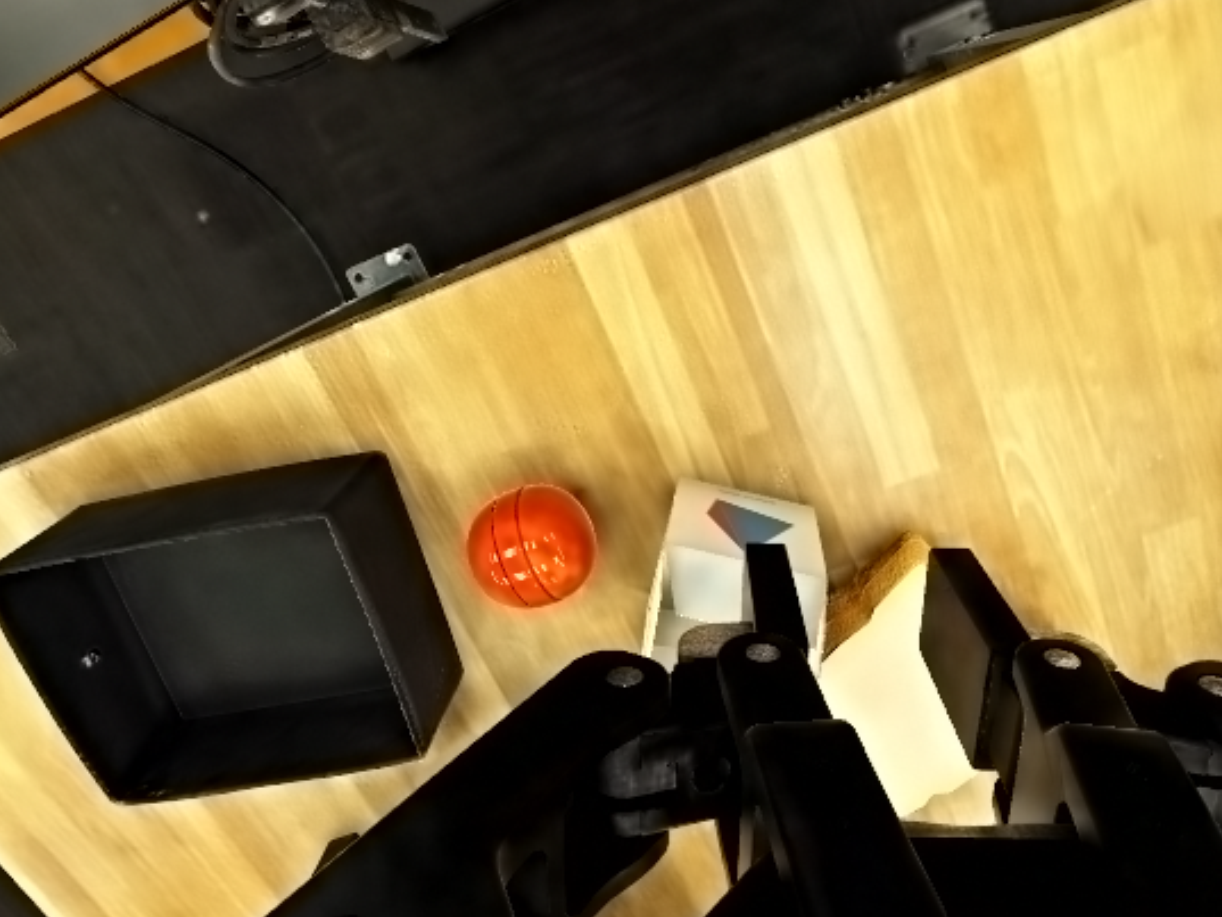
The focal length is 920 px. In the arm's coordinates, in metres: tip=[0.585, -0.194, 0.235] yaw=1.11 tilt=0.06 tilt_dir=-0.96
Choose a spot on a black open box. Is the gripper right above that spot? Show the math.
Black open box: pixel (176, 651)
Where the gripper would land: (782, 296)
Gap right in the image ≈ -0.307 m
Gap up in the image ≈ -0.197 m
Image right, in the arm's axes = (cos(yaw), sin(yaw)) = (cos(1.11), sin(1.11)) = (0.445, 0.896)
Image up, in the arm's axes = (-sin(yaw), cos(yaw)) = (-0.896, 0.445)
Move = gap right * image right + gap up * image up = -0.307 * (0.445, 0.896) + (-0.197) * (-0.896, 0.445) = (0.040, -0.363) m
Goal = tip + move = (0.585, -0.194) + (0.040, -0.363) = (0.625, -0.557) m
Distance to move = sqrt(0.040^2 + (-0.363)^2) = 0.365 m
Lined up (within 0.02 m)? 0.365 >= 0.02, so no
